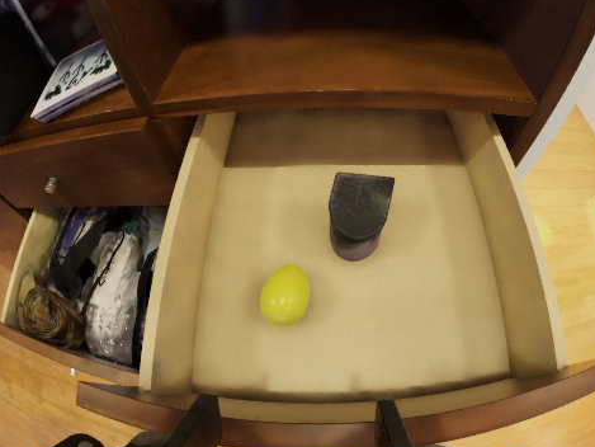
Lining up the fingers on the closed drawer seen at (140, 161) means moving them 6.5 inches to the left and 5.0 inches up.
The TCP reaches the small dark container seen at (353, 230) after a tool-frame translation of 1.3 inches to the right, 2.6 inches up and 5.2 inches forward.
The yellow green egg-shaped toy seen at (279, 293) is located 4.9 inches from the end effector's fingertips.
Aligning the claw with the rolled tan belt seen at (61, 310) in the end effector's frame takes 13.5 inches to the left and 2.2 inches down.
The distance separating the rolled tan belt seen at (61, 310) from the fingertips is 15.7 inches.
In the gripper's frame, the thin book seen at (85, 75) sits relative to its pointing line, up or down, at 8.3 inches up.
